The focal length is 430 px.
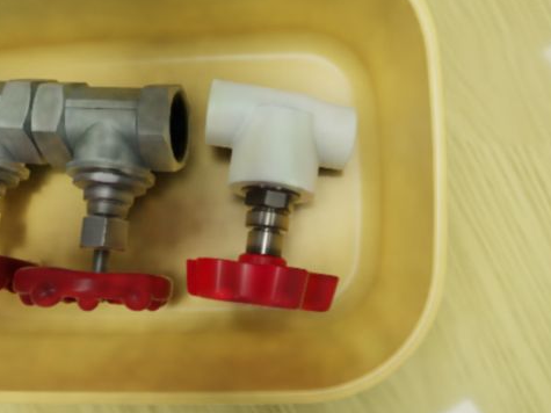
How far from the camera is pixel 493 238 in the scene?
20.6 cm

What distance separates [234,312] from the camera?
0.689 feet

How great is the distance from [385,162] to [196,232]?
9.7 cm

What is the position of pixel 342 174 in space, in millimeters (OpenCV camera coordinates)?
(33, -15, 209)

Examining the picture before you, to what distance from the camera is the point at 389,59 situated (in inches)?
6.94

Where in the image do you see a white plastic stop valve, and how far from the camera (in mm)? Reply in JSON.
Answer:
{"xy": [272, 158], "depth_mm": 170}

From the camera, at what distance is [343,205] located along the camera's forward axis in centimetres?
20.9

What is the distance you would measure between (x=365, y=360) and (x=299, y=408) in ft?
0.252

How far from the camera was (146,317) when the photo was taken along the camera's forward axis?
21.2cm

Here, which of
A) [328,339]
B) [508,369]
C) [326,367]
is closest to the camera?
[326,367]

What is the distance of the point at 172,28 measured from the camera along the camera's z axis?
0.664 ft

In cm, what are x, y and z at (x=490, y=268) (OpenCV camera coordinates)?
(10.3, 3.0, 20.5)

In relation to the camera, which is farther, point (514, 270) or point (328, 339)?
point (514, 270)

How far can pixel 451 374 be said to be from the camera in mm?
205

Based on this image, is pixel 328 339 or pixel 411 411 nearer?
pixel 328 339

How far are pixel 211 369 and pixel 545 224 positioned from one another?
0.168 m

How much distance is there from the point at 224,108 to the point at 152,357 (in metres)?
0.108

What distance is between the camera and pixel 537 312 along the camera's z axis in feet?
0.667
